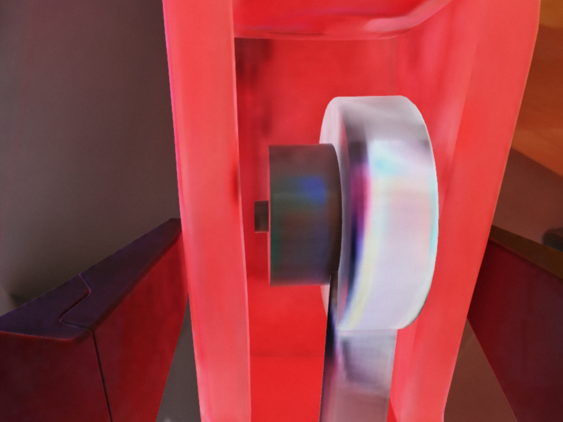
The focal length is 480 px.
**Question:** Tell me the distance from the viewpoint to the silvery-white disc at (353, 214). Measure in meters.
**Answer:** 0.067 metres

**Question:** Please report the distance between the lens and pixel (364, 119). Measure in meters.
**Answer:** 0.072 metres

**Question:** How far does the camera sit from pixel (324, 274)? Measure in meters.
**Answer:** 0.079 metres

**Question:** depth from camera for pixel (158, 360)
Measure in meters.
**Answer:** 0.086 metres

**Question:** Does pixel (405, 126) appear deeper in the image than pixel (501, 375)? (yes/no)
**Answer:** No

**Question:** Give me the depth of pixel (207, 115). Measure in meters.
**Answer:** 0.073 metres

